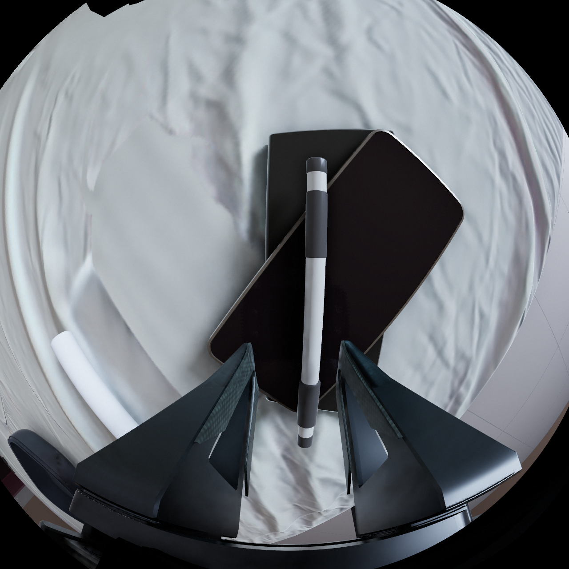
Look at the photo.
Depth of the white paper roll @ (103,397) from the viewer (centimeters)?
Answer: 14.0
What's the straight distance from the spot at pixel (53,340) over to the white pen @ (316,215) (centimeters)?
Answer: 22.1
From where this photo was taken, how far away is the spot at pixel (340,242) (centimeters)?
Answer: 11.2
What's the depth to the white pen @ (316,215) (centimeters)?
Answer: 10.0
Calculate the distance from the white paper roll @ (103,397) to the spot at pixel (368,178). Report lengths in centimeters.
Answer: 24.3
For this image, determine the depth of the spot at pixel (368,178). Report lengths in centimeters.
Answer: 10.6
